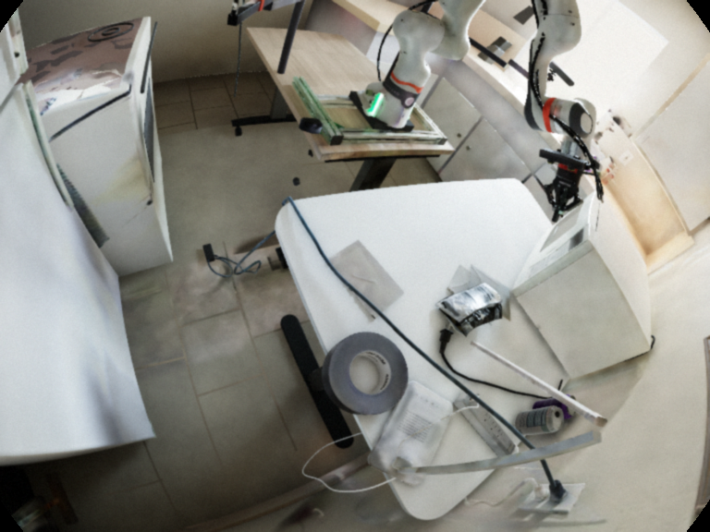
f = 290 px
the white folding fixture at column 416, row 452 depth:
484 millimeters.
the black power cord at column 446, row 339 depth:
624 millimeters.
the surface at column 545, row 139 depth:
1352 millimeters.
